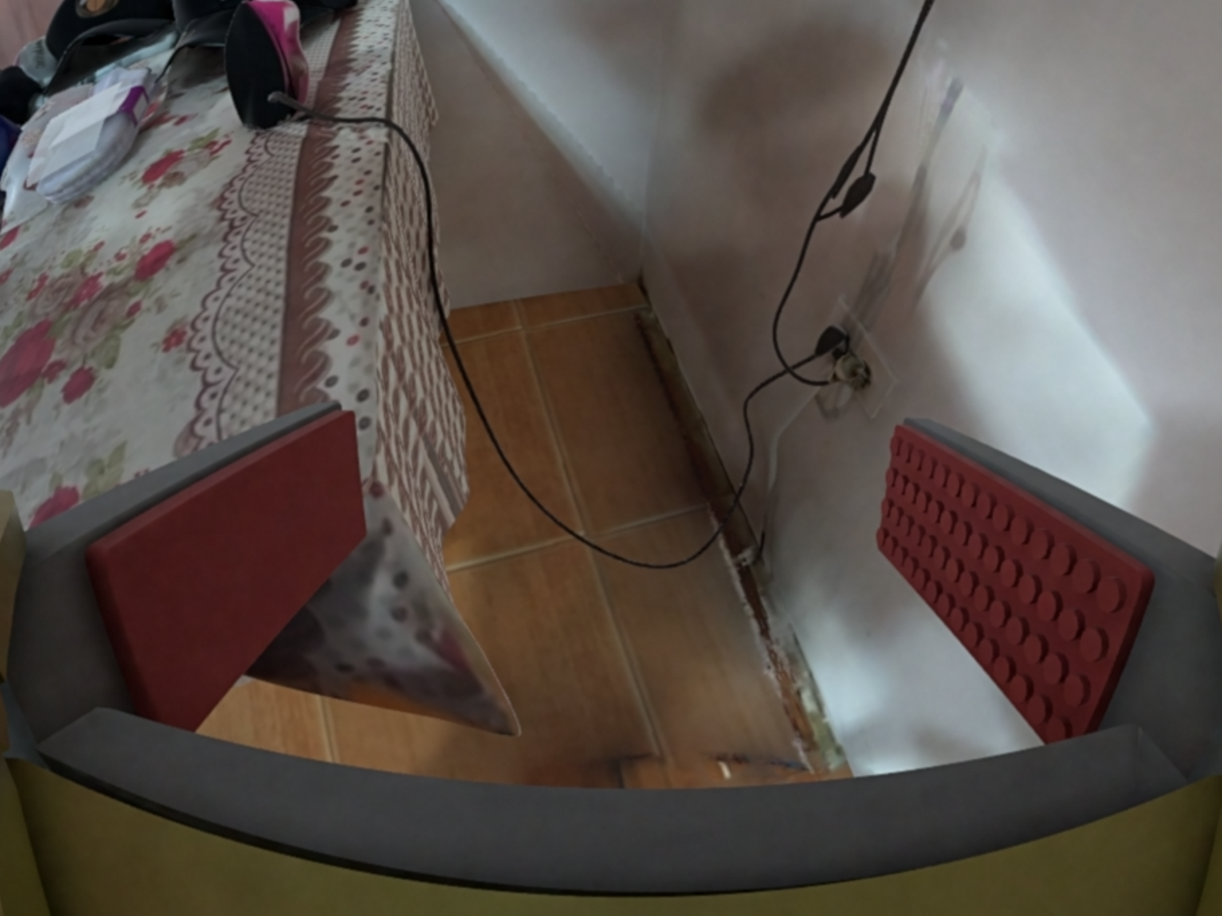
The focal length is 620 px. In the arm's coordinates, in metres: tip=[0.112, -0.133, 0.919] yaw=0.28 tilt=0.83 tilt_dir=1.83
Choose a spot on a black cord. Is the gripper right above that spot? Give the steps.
Black cord: pixel (403, 133)
Where the gripper would land: (598, 763)
Error right in the picture ≈ -0.153 m
Error up in the picture ≈ 0.317 m
Picture right, in the arm's axes = (cos(yaw), sin(yaw)) = (cos(0.28), sin(0.28)) = (0.961, 0.276)
Picture up, in the arm's axes = (-sin(yaw), cos(yaw)) = (-0.276, 0.961)
Move = error right * picture right + error up * picture up = -0.153 * (0.961, 0.276) + 0.317 * (-0.276, 0.961) = (-0.235, 0.262) m
New position = tip + move = (0.112, -0.133) + (-0.235, 0.262) = (-0.123, 0.129) m
Length of the move = sqrt((-0.235)^2 + 0.262^2) = 0.352 m
Lined up (within 0.02 m)? 0.352 >= 0.02, so no
